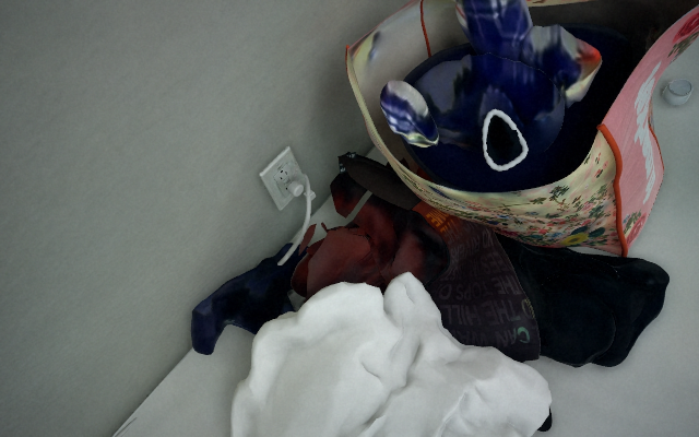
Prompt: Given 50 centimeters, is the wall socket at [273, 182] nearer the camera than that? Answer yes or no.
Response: no

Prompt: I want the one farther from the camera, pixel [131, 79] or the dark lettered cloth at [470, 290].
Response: the dark lettered cloth at [470, 290]

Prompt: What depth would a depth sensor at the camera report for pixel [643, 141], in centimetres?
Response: ~68 centimeters

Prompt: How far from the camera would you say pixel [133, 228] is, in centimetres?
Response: ~66 centimeters

